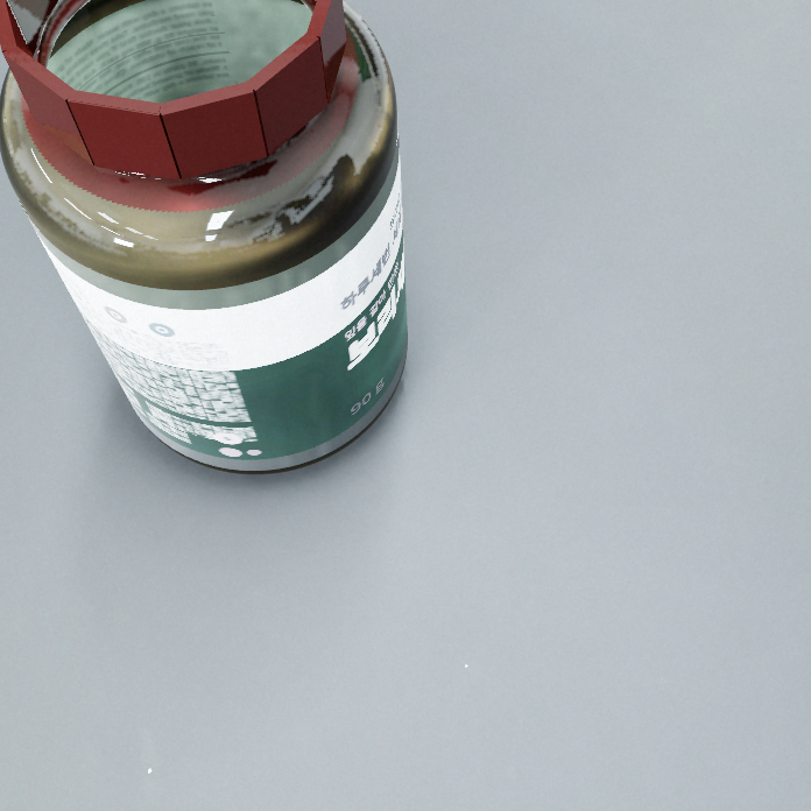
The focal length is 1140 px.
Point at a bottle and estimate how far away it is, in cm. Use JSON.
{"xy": [167, 47], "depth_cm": 21.5}
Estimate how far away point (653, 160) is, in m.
0.292
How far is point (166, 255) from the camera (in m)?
0.168
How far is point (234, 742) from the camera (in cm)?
22.1
